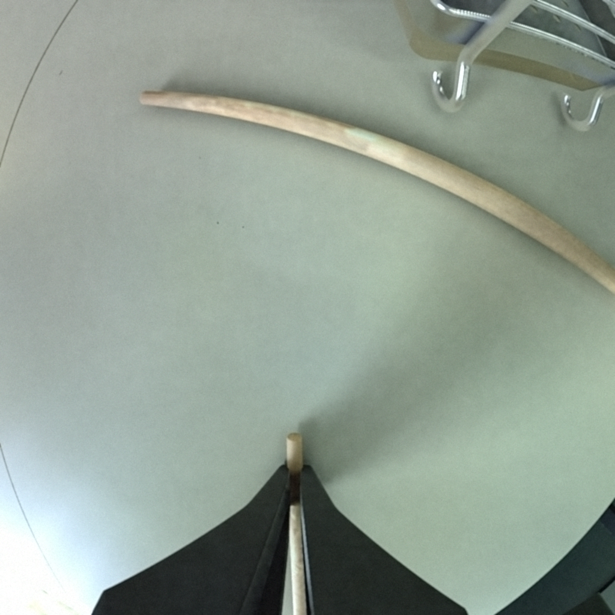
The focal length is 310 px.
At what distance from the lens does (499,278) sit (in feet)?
0.26

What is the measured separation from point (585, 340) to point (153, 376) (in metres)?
0.15

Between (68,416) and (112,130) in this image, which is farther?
(68,416)

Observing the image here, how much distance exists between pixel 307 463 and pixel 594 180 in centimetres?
14.6

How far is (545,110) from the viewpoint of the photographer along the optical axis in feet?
0.22

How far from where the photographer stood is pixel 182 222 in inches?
3.01

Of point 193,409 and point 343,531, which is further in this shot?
point 193,409

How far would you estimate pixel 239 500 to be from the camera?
3.78 inches

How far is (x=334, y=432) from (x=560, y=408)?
93mm

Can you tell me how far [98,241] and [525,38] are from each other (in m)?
0.13

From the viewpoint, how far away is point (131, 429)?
0.09 metres

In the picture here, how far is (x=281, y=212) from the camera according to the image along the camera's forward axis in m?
0.08

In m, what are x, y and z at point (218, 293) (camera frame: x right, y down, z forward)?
(-0.024, -0.004, 0.080)

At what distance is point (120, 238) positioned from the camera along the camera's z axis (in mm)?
77

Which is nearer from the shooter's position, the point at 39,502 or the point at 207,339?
the point at 207,339

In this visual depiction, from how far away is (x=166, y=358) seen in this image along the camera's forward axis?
0.09 metres

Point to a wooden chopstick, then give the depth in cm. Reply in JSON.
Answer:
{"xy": [354, 137], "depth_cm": 6.5}

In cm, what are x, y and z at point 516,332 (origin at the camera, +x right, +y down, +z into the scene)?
(6.7, 0.8, 8.2)
